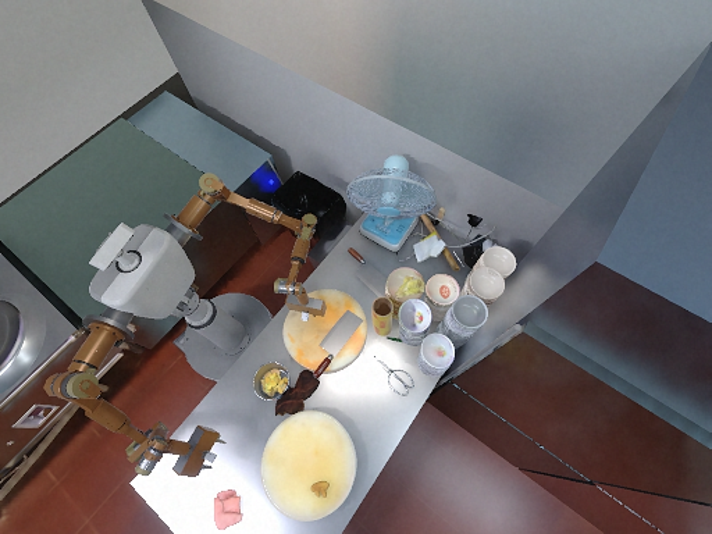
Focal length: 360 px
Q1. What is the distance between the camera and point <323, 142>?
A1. 2.05m

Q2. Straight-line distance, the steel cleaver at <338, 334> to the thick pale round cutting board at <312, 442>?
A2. 0.44m

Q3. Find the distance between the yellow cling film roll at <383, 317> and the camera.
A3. 1.40m

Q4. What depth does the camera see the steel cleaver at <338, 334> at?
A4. 1.60m

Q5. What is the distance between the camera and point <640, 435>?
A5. 0.83m

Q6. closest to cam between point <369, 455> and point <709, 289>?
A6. Point <709, 289>

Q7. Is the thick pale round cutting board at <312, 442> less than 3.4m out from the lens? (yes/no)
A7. Yes

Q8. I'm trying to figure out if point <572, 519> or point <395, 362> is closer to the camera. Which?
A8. Point <395, 362>

